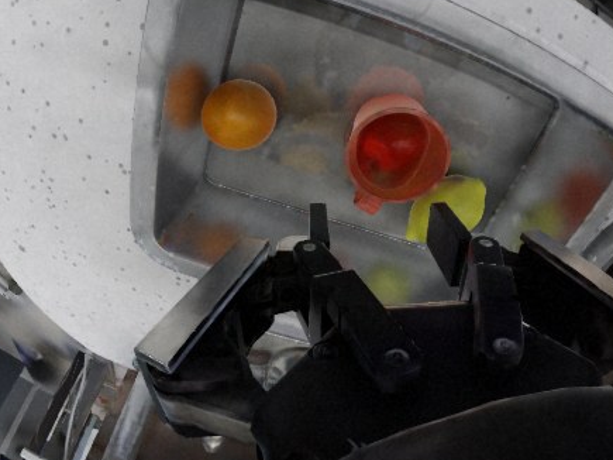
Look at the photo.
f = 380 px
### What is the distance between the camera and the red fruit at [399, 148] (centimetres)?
17.7

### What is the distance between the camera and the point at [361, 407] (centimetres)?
7.0

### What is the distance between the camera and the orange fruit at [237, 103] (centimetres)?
18.7

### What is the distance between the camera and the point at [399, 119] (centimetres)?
17.7

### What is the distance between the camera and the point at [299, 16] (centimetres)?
18.5

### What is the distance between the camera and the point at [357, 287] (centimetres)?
9.6

